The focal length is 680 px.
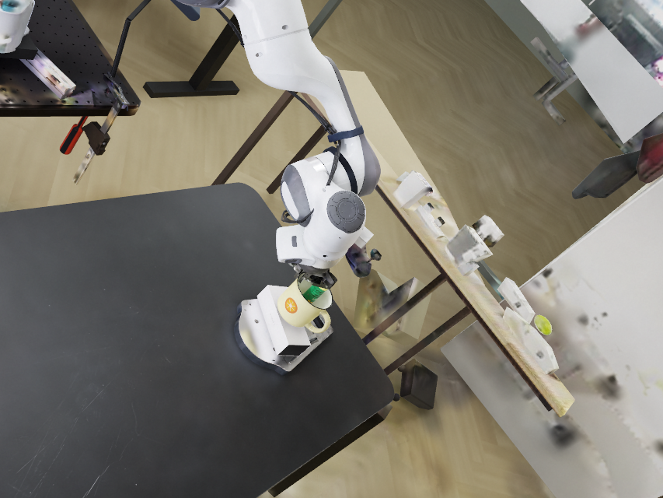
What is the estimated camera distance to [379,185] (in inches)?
91.67

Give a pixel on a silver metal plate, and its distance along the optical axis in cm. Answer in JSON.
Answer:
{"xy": [252, 338], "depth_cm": 144.2}

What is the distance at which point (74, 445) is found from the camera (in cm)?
107.0

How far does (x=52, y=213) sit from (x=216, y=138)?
1.941 m

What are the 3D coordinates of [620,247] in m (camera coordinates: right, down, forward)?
(1.178, -0.008, 2.772)

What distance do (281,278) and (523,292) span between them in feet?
5.524

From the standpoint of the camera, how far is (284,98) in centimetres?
250.9

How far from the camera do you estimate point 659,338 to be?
2.768 meters

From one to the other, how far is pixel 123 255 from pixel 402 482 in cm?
163.7

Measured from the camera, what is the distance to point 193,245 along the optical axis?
153.3 cm

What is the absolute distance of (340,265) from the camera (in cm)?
321.9

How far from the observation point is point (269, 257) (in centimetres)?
168.2

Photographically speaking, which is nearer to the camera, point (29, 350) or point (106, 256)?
point (29, 350)

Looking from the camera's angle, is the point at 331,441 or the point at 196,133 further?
the point at 196,133

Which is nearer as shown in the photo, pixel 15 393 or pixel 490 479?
pixel 15 393

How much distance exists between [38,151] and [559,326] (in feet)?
7.350

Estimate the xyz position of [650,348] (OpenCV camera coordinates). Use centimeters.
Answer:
(131.0, 40.7, 279.3)

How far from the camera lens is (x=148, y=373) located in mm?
1242
